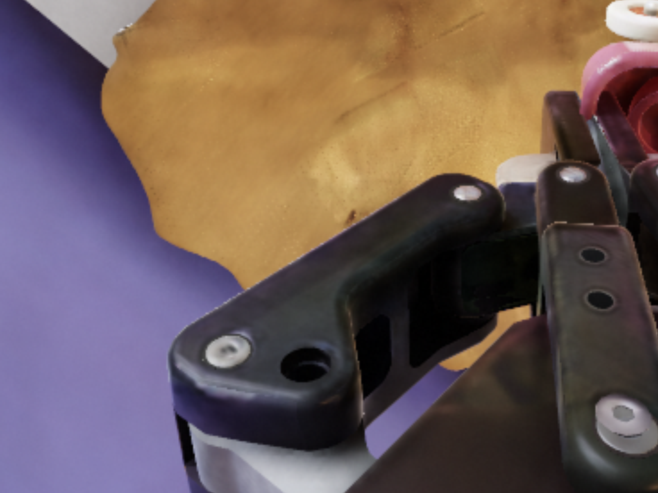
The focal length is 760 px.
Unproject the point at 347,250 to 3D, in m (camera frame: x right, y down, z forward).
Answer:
(0.003, 0.000, 0.108)

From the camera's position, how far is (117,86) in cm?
21.7

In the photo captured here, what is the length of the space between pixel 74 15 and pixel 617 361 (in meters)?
0.228

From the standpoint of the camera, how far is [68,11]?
0.836 ft

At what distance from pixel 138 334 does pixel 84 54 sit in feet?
0.420

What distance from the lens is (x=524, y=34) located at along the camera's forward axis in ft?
0.742

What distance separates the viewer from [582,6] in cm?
22.0

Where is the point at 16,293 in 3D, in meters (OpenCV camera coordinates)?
(-0.082, 0.011, 0.216)

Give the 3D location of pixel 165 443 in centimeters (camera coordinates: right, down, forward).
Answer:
(-4.3, 5.2, 21.9)

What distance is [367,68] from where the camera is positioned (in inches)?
9.00

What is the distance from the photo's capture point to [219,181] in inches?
9.53

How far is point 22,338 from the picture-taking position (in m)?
0.209

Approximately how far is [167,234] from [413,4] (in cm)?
10.4

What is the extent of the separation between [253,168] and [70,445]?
92 millimetres

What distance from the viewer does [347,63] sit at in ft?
0.744

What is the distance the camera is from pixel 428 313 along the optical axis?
5.15 inches
